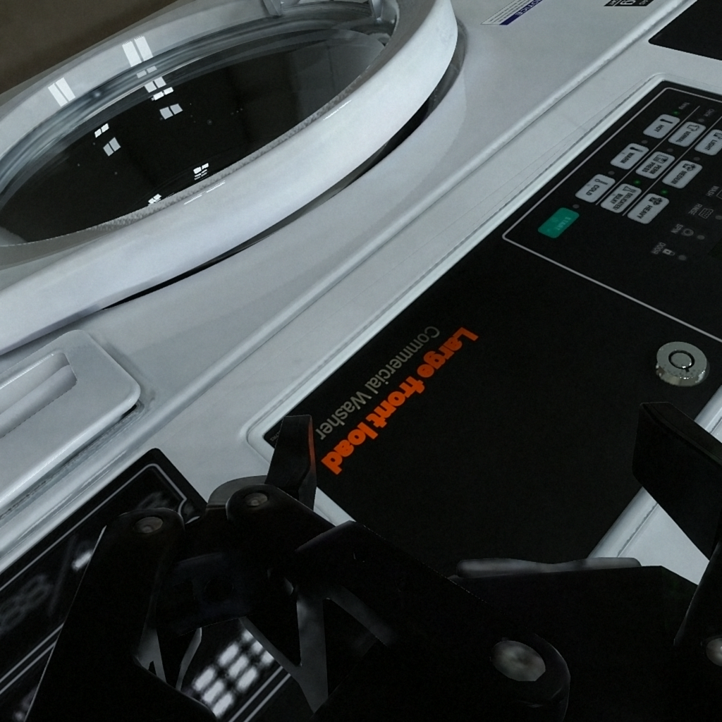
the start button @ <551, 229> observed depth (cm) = 31.8
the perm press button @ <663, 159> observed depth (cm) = 33.7
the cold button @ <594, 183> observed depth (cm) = 33.4
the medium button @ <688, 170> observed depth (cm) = 32.9
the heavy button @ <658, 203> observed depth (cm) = 31.7
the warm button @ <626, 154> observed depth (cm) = 34.5
